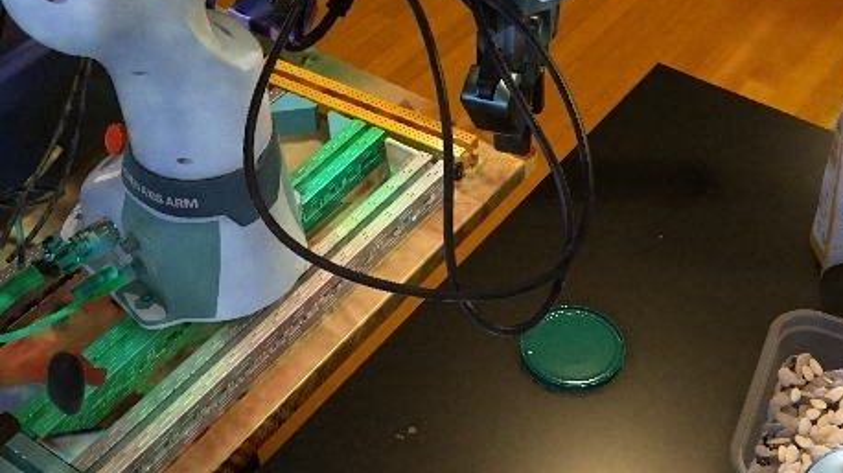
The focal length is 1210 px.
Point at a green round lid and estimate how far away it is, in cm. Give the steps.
Position in the image: (584, 365)
Endpoints: (519, 348), (625, 348)
Apparent span = 625 − 519 = 106 px
Physical span ≈ 8.8 cm
Distance = focal length × physical span ÷ apparent span = 1210 × 8.8 ÷ 106 = 100.5 cm
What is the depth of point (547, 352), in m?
1.01
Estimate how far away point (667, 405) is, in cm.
97.2
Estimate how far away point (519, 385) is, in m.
0.99
